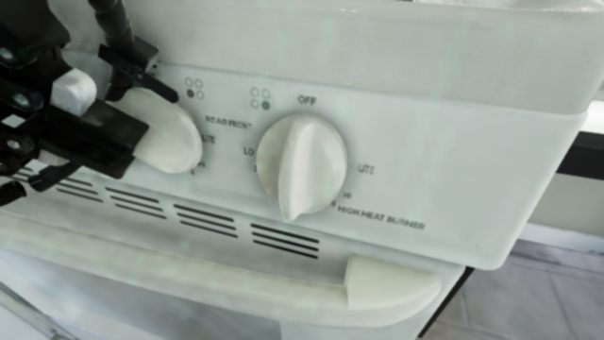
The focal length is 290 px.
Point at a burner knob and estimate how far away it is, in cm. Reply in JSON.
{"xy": [295, 160], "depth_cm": 13.0}
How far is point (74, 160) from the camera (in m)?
0.14
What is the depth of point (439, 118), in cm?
13.0
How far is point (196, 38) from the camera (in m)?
0.14
